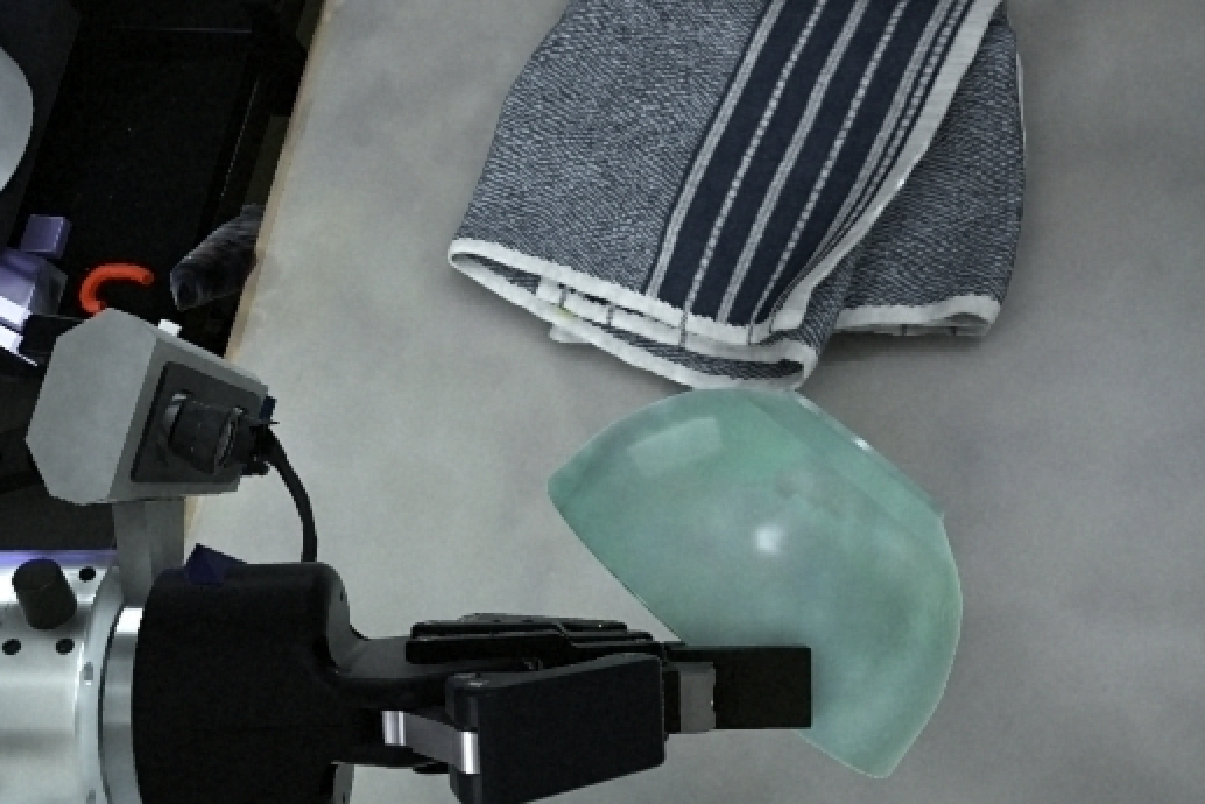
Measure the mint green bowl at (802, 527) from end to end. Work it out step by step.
Real size ≈ 12.4 cm
Opposite edges: (620, 417), (946, 681)
Apparent size = √((946 - 620)² + (681 - 417)²) = 419 px
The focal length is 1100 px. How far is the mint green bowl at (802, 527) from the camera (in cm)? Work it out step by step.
Depth = focal length × real size / apparent size = 1100 × 12.4 / 419 = 32.6 cm
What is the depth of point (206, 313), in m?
0.720
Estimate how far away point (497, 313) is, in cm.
62.4
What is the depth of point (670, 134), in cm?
56.5
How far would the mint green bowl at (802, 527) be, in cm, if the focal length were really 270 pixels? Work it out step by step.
Depth = focal length × real size / apparent size = 270 × 12.4 / 419 = 8.0 cm
